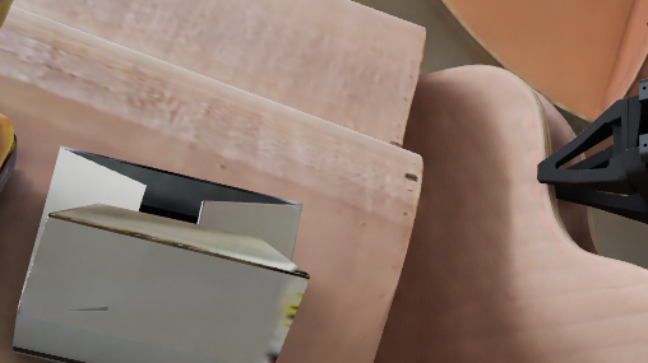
### How far is the white cardboard box located at (97, 311) from where the picture was taken in meters? Roughly is fine. Digits only.
1.0

### Judging from the image, how far is the white cardboard box located at (97, 311) from the spot at (253, 33) in meters? Roughly is fine. Digits only.
0.4

### Estimate depth: the spot at (190, 298). [meters] Roughly is fine. Digits only.
1.0

